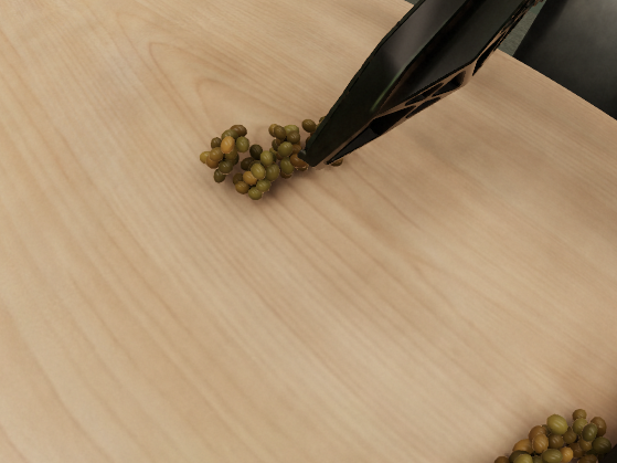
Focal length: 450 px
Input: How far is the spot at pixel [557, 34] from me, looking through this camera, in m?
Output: 0.206 meters
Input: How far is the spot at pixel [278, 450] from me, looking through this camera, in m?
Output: 0.092 meters
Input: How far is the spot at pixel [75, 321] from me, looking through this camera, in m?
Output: 0.106 meters
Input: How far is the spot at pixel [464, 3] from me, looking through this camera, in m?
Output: 0.078 meters
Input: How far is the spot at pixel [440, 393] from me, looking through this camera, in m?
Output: 0.099 meters
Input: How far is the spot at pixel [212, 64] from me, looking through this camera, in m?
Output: 0.167 meters
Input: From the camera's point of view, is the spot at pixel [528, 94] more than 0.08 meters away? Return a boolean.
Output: true
